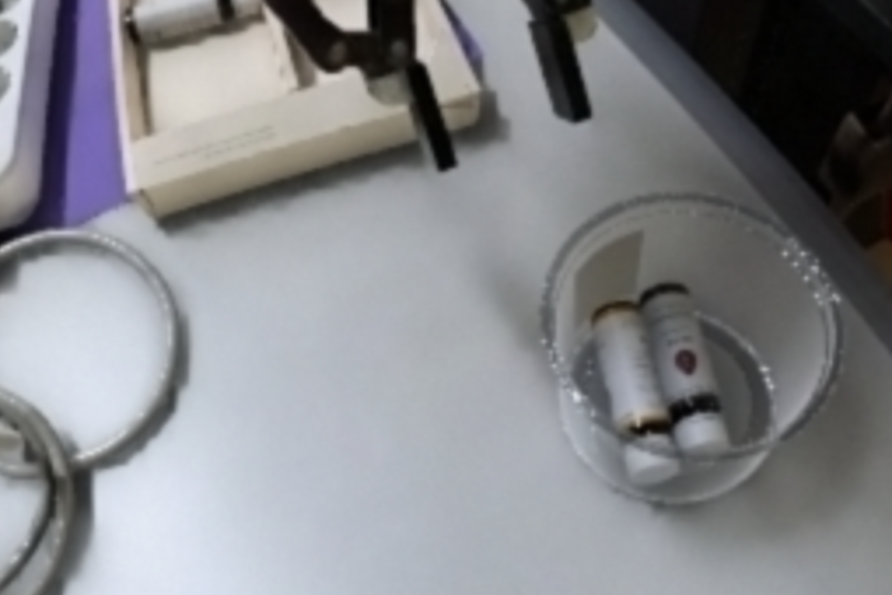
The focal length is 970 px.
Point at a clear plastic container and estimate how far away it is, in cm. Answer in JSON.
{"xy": [746, 274], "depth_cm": 40.6}
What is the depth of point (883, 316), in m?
0.445
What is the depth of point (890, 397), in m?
0.423
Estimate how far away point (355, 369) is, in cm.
44.2
